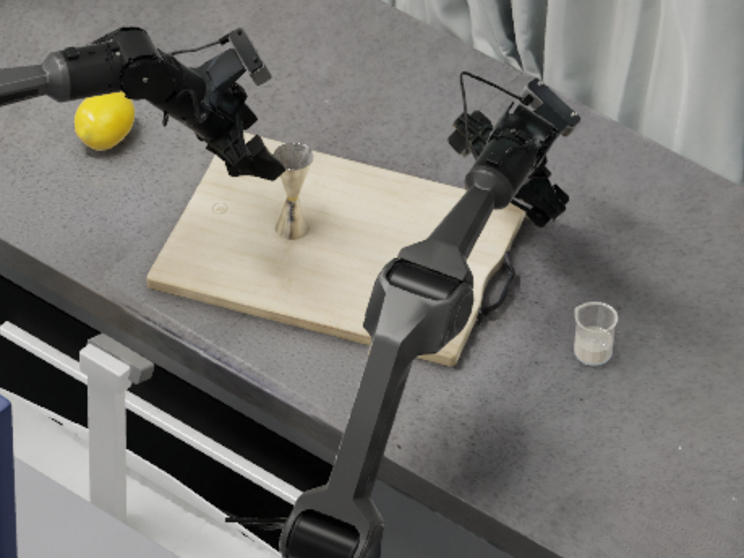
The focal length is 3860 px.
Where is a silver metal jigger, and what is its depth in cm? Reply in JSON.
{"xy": [292, 216], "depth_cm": 450.0}
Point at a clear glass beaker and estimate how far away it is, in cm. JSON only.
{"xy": [587, 347], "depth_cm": 438.7}
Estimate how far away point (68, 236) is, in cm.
453.7
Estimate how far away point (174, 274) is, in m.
4.470
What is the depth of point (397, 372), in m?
4.108
